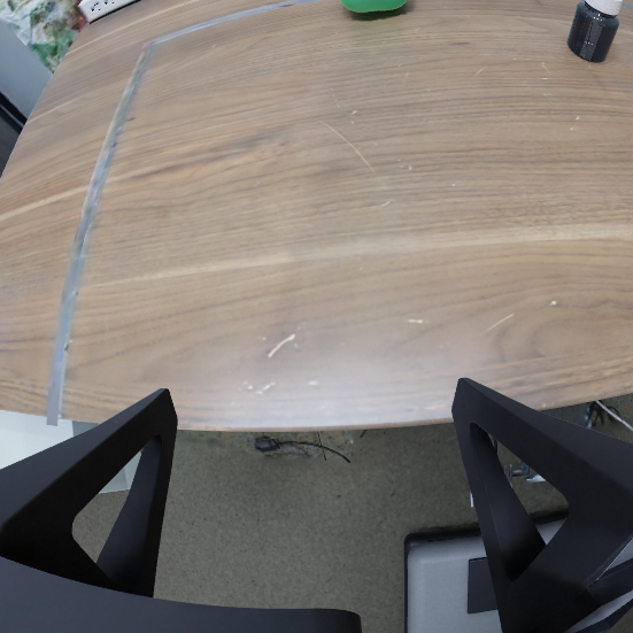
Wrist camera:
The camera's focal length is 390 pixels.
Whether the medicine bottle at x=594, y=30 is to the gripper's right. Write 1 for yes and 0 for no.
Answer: 1
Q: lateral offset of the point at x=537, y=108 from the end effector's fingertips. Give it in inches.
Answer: right by 7.7
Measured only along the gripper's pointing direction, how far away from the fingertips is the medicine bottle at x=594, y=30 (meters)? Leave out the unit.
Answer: 0.226
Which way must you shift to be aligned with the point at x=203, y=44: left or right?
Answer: left
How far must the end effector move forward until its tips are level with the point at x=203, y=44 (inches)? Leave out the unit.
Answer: 15.0
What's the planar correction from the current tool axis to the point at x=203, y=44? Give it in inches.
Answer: left by 4.6 / up by 7.2
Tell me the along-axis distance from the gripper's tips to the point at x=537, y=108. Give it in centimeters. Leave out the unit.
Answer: 21.1
